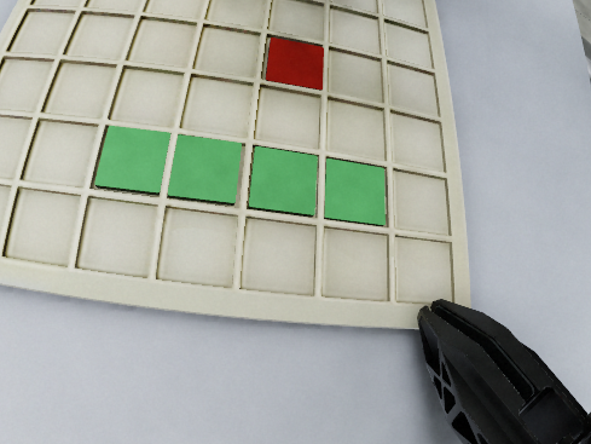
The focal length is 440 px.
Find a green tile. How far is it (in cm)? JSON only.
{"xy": [277, 169], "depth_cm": 16.2}
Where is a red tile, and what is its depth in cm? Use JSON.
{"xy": [310, 69], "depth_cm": 18.1}
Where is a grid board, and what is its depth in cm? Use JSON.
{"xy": [134, 33], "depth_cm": 16.5}
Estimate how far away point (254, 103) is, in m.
0.17
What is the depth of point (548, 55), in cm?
25.2
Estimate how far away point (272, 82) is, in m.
0.17
